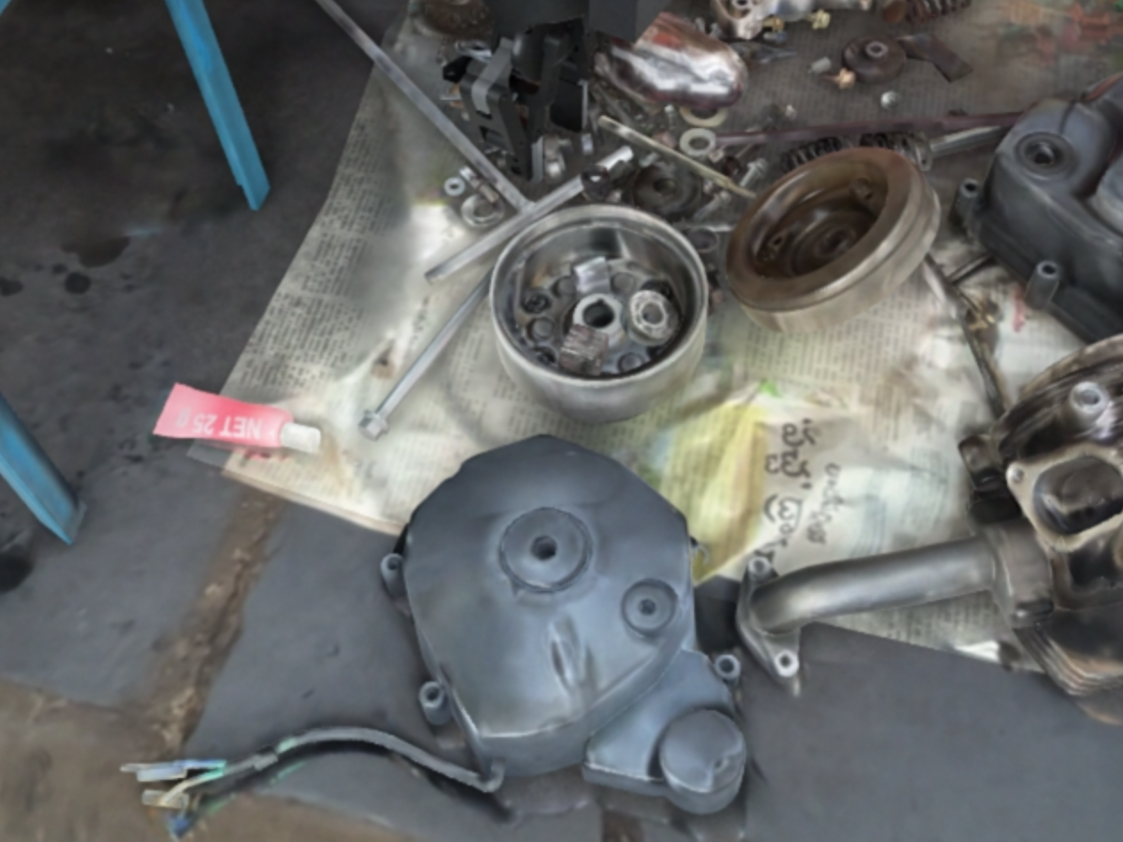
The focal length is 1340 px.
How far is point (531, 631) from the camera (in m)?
0.58
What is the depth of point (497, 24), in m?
0.69
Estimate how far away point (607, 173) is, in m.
0.77
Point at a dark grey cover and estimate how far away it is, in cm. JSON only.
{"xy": [588, 565], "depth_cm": 60.0}
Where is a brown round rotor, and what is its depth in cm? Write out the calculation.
Position in the image: (828, 209)
Opposite edges: (736, 302), (925, 176)
Apparent size = sqrt((925 - 736)^2 + (302 - 176)^2) = 227 px
Physical size: about 11.2 cm
Distance = focal length * physical size / apparent size = 1340 * 11.2 / 227 = 66.1 cm
